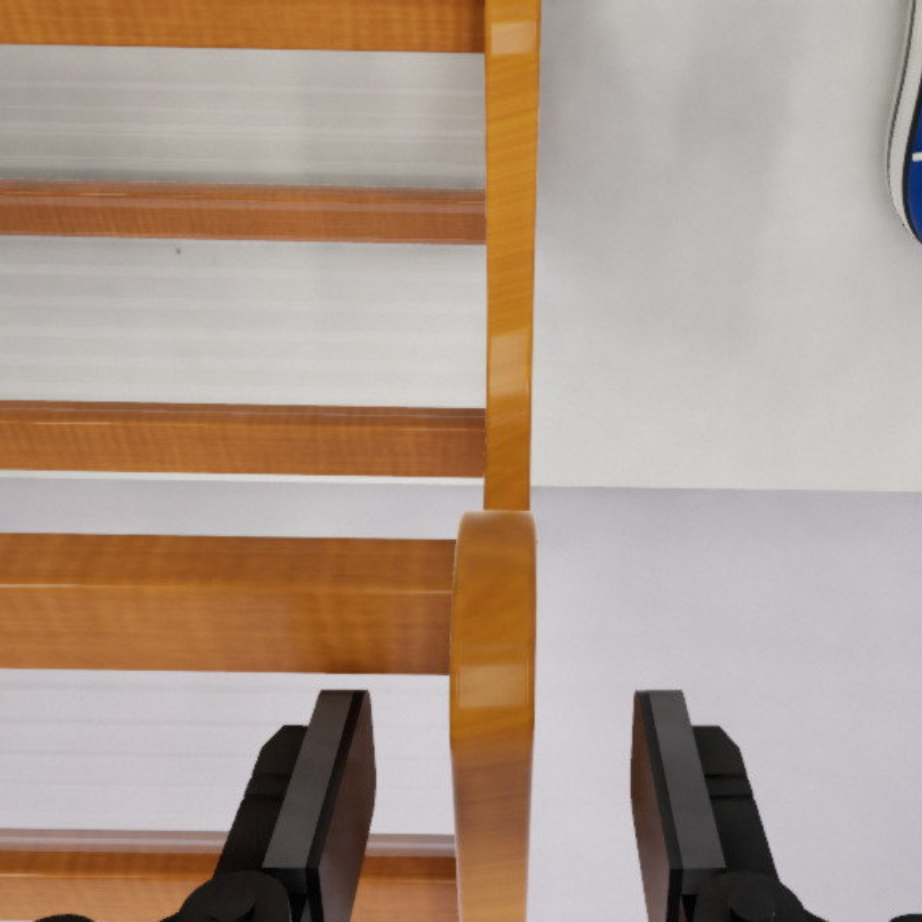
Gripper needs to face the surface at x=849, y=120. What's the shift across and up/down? 0.126 meters to the right, 0.057 meters up
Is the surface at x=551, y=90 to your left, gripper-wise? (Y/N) N
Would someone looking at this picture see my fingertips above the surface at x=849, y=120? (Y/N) N
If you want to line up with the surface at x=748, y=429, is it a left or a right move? Right
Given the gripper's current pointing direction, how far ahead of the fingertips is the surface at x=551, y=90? Around 0.296 meters
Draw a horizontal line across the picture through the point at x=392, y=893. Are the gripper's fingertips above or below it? Above
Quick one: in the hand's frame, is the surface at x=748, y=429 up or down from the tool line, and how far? 0.091 meters down
